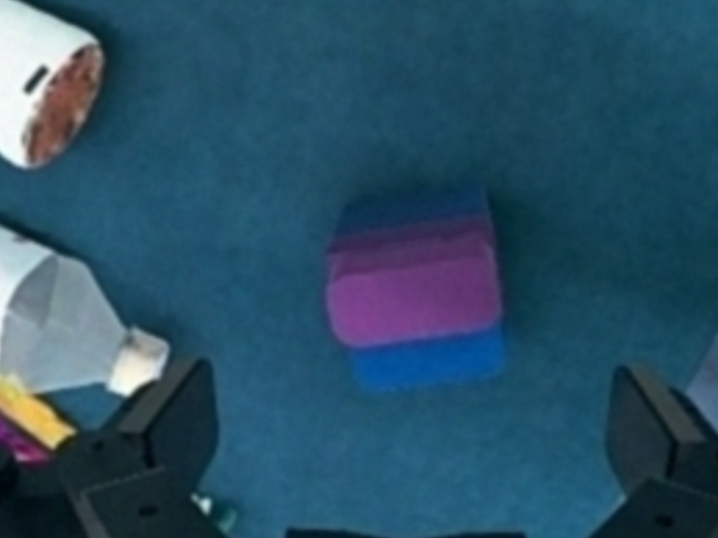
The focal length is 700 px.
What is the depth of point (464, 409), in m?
0.367
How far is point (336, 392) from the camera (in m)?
0.362
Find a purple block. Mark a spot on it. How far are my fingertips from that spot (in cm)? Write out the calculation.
Where the fingertips would meet: at (412, 393), depth ≈ 15.2 cm
Purple block: at (411, 300), depth ≈ 25.1 cm
Forward = object depth - fingertip depth = 25.1 - 15.2 = 9.9 cm
Right of the fingertips ≈ -0.3 cm
Down from the fingertips ≈ -1.9 cm
Straight-line distance = √(forward² + right² + down²) = √(9.9² + (-0.3)² + (-1.9)²) = 10.1 cm
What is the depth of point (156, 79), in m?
0.289
